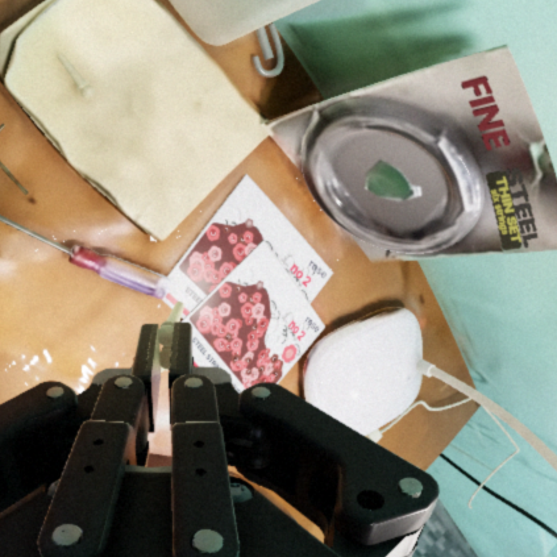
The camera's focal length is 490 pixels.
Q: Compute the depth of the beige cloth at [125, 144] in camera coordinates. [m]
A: 0.248 metres.
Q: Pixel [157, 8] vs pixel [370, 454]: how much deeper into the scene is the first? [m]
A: 0.130 metres.
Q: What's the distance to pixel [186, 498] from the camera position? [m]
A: 0.086 metres.
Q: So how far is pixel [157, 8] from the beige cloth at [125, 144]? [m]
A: 0.081 metres.
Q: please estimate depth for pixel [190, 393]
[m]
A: 0.125 metres.
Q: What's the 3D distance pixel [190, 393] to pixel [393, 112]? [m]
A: 0.168 metres.
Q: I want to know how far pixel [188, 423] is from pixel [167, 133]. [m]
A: 0.193 metres.
